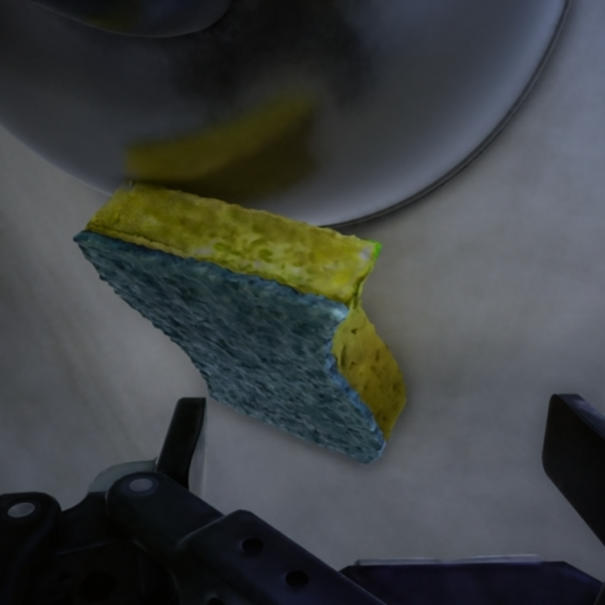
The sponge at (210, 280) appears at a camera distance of 136 mm.
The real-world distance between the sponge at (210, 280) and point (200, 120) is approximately 34 mm.
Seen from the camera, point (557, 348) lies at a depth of 210 mm.
